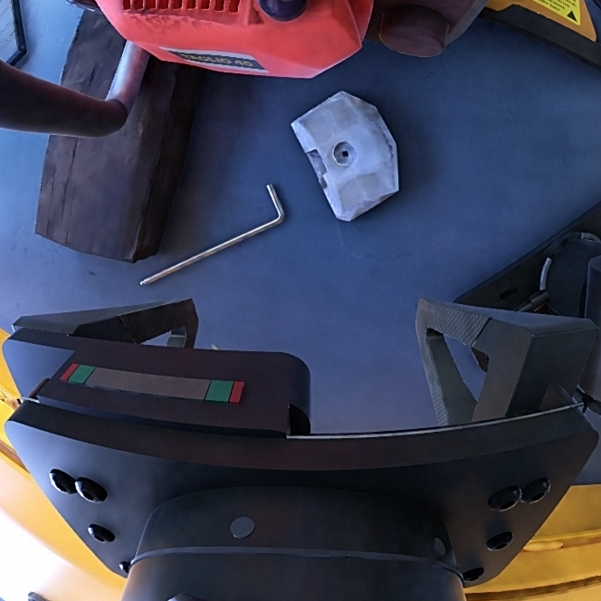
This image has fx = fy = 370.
[request] Tell me if the silver hex key at (207, 253) is farther away than the orange chainsaw at (183, 11).
[reply] yes
[request] What's the z-distance of the grey angular block at (344, 132) from the camera (centimeters)? Just the number.
[reply] 22.6
[request] Would the spot at (89, 53) be farther from the viewpoint than the spot at (29, 196)?
[reply] no
[request] which one closer to camera, the spot at (472, 361) or the spot at (136, 306)?
[reply] spot at (136, 306)
[request] I'm wondering how far the orange chainsaw at (183, 11) is from the grey angular block at (344, 132). [centimeters] Just the number.
[reply] 13.7
[request] Pick the farther one: the spot at (81, 157) or the spot at (472, 364).
[reply] spot at (472, 364)
[request] Find the distance between the spot at (472, 364) and the silver hex key at (207, 253). [centimeters] Just the number.
[reply] 23.4
